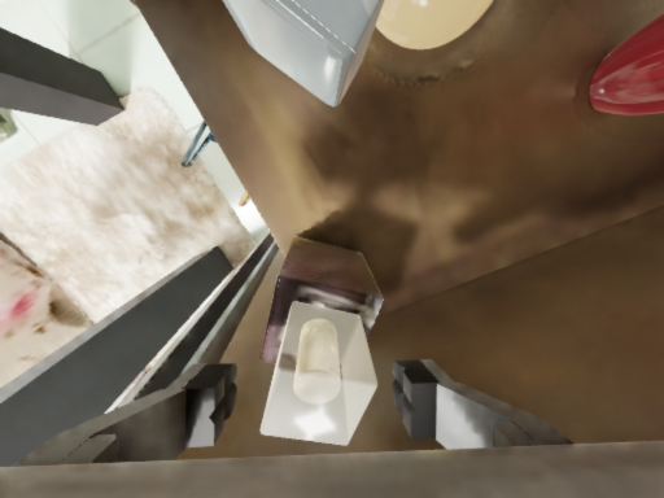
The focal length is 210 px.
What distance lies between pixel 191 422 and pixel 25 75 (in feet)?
3.46

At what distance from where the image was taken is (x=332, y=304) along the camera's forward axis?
0.10 m

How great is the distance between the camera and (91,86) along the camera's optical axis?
749mm

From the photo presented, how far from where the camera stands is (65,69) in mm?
683

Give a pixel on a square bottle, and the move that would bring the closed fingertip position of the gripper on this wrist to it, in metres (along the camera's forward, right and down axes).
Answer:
(331, 269), offset (0.032, 0.006, -0.040)

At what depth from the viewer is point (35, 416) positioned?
1.211 feet

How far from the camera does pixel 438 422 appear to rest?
6.7cm

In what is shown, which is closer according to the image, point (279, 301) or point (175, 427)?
point (175, 427)

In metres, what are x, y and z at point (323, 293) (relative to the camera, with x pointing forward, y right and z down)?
(0.100, -0.004, 0.021)

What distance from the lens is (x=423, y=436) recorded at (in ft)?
0.22

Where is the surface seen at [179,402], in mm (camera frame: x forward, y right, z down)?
(62, -44, 45)

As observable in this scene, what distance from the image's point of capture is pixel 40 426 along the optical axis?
370 millimetres

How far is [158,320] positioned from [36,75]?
762 mm

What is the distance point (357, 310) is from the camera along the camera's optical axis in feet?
0.34

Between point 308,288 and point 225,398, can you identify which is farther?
point 308,288

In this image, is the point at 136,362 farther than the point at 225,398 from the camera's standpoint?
Yes

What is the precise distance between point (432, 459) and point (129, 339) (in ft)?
2.51

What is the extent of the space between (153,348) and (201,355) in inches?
20.10
